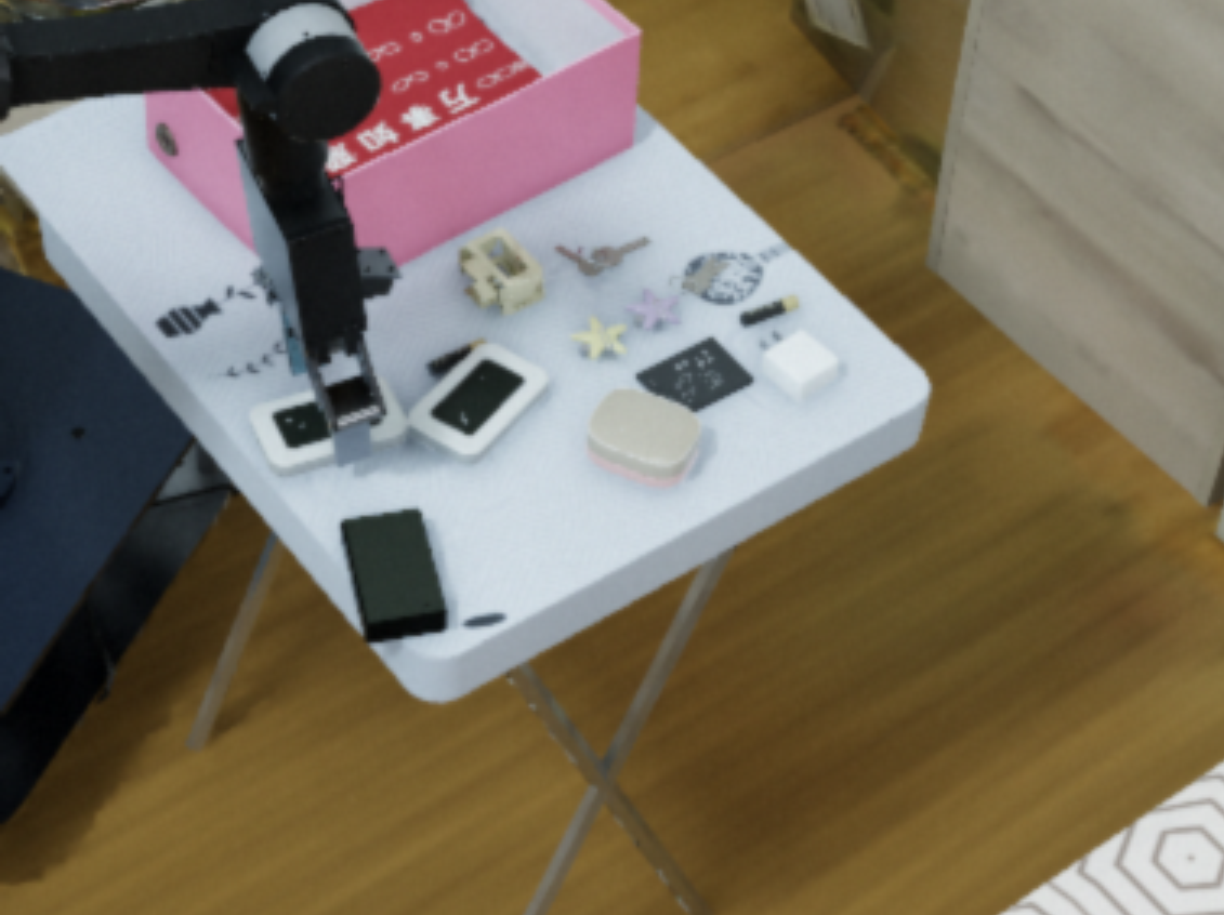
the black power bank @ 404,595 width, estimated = 0.05m
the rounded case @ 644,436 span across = 0.07m
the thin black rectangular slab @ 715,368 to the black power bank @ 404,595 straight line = 0.29m
